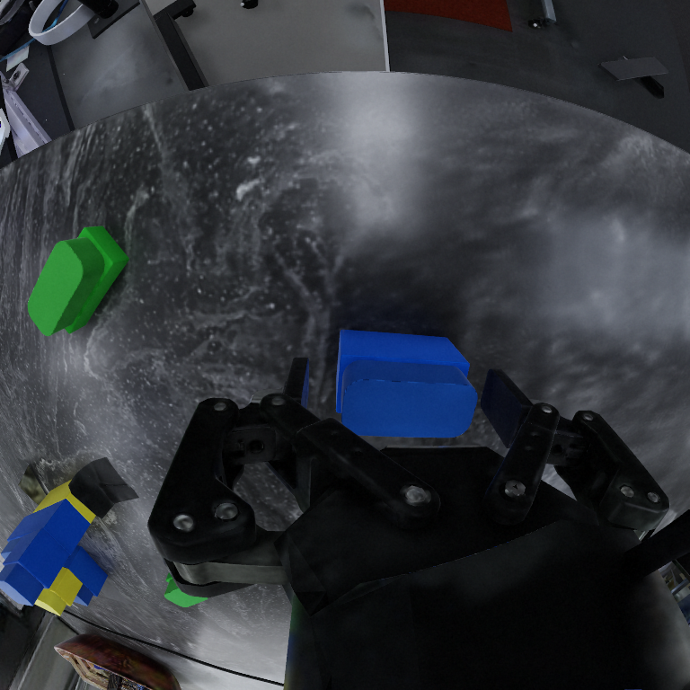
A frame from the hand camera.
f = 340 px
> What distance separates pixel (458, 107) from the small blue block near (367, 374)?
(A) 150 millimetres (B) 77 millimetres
A
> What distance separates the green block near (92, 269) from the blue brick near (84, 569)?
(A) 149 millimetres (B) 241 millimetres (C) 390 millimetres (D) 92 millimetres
C
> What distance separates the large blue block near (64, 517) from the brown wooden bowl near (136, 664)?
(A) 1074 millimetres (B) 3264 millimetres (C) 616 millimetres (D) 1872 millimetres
C
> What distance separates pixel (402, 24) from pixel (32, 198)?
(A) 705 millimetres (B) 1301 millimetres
B
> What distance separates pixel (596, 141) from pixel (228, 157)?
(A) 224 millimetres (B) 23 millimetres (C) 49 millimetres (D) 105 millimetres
A
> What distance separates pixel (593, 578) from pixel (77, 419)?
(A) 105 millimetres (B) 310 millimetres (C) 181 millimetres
B
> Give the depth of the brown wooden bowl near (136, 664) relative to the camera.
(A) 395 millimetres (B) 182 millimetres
A
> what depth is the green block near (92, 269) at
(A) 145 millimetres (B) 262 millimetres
A
